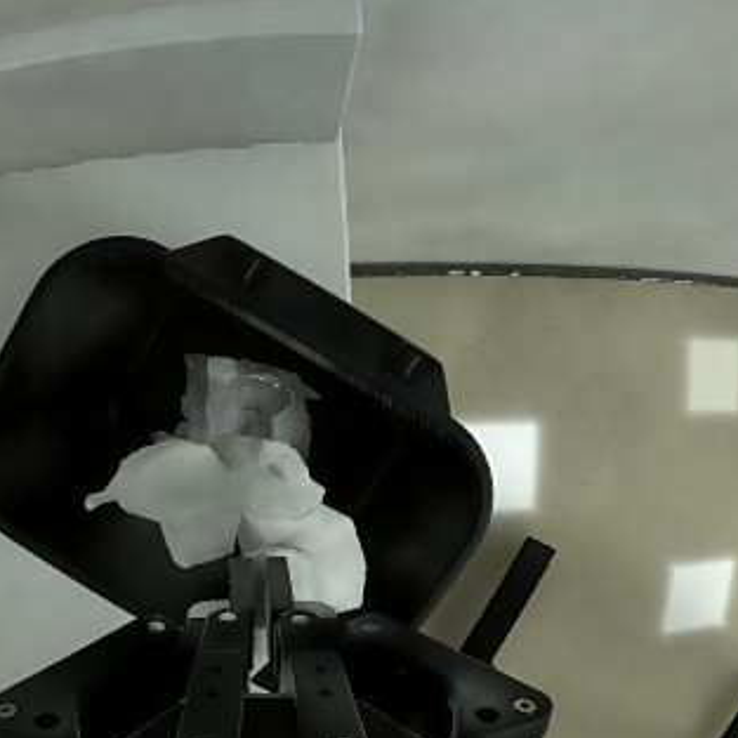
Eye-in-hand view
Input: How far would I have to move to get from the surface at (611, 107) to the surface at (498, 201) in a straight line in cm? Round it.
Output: 29
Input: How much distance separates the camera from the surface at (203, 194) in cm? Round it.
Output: 38
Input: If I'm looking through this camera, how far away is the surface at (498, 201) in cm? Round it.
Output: 66
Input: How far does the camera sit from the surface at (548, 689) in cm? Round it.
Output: 136
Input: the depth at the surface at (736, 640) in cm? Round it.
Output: 142
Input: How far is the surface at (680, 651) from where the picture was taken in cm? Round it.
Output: 140
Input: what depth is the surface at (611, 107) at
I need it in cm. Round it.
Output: 37
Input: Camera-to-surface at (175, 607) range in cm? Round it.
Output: 24
